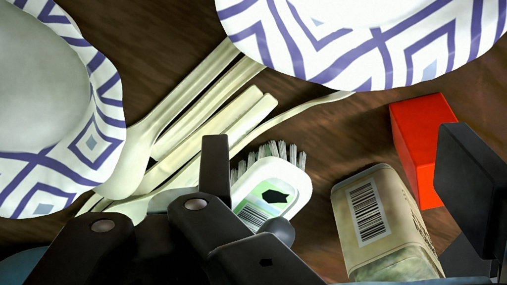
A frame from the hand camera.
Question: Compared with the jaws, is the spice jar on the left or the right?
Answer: right

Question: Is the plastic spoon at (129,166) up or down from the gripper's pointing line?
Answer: down

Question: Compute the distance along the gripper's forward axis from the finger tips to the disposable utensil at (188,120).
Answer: 148 millimetres

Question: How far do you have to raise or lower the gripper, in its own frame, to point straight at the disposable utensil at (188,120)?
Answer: 49 millimetres down

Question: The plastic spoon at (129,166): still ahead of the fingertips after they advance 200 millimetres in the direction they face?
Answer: no

